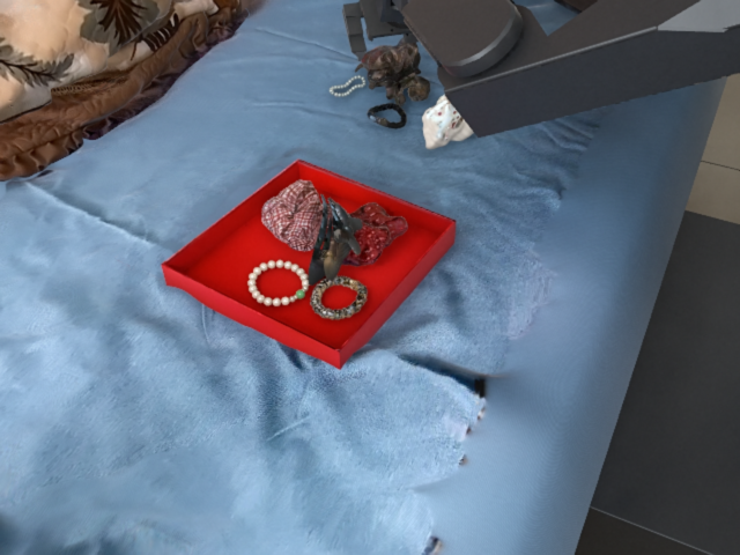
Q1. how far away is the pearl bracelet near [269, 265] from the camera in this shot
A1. 92.6 cm

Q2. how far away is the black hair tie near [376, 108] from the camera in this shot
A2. 117.0 cm

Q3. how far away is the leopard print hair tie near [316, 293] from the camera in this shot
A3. 88.9 cm

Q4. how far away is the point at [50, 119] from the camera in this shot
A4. 109.3 cm

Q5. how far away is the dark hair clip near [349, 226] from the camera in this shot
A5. 89.9 cm

